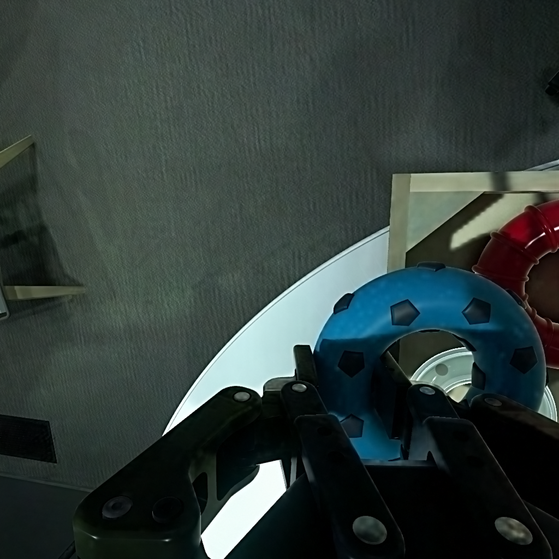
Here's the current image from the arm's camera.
* **pixel (516, 398) observed depth (mm):** 148
* **3D distance between pixel (138, 502) and pixel (516, 398) (mm):** 141
* **camera depth of pixel (138, 502) (mm):** 75
* **closer to viewer pixel (523, 216) vs pixel (118, 380):** pixel (523, 216)
* **pixel (331, 499) camera depth (mm):** 72
* **pixel (145, 203) z distance from camera (mm):** 1494
